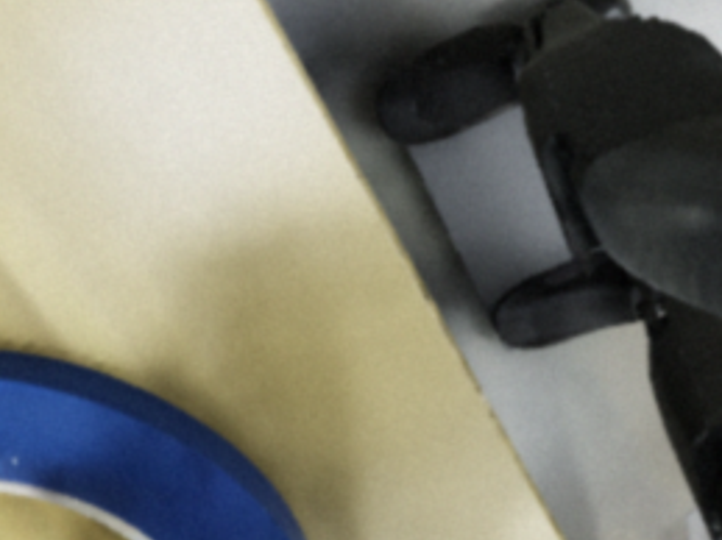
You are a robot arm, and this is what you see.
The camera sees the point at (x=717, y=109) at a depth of 349 mm.
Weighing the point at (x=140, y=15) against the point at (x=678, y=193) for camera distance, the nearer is the point at (x=140, y=15).
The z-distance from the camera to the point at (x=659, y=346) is 596 mm.
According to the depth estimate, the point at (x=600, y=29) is 493 mm from the camera.
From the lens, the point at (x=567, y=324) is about 759 mm away.
